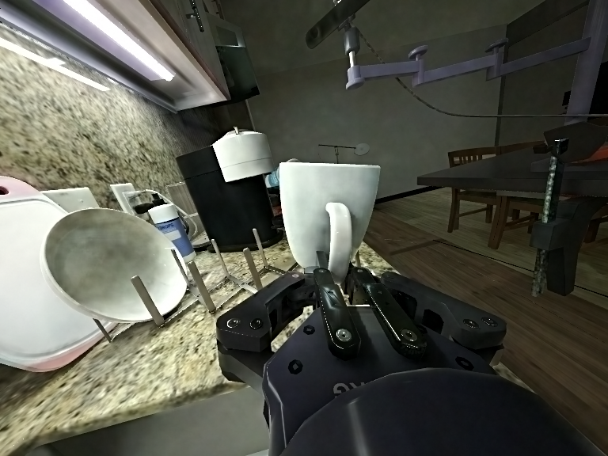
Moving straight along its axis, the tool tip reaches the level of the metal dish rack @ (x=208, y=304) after 109 millimetres.
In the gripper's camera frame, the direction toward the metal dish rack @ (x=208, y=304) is down.
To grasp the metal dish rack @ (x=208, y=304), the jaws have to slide left.
